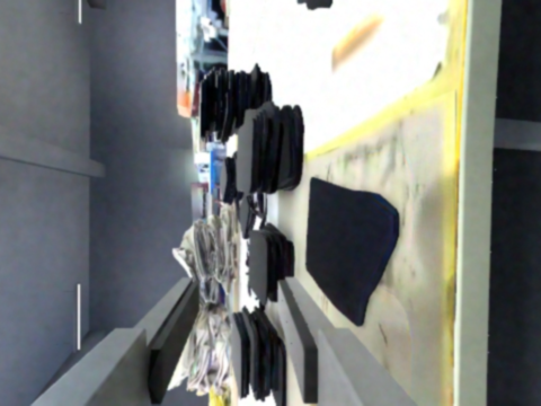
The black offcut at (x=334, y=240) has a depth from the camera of 305mm.
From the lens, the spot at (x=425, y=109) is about 196mm away.
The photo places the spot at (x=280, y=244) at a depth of 425mm.
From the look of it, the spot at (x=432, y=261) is 190mm from the camera.
